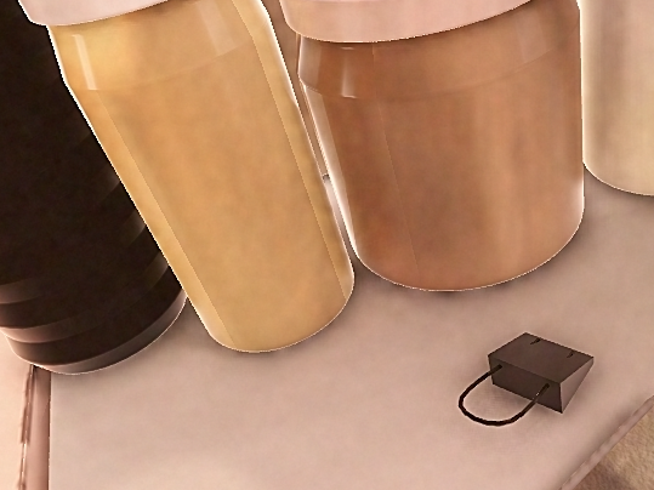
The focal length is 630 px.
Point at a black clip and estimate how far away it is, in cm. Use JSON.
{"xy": [538, 360], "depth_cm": 19.1}
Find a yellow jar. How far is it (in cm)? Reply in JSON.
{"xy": [267, 278], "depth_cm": 21.1}
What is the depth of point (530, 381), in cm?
18.7
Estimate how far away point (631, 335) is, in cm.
20.6
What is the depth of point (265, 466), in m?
0.195
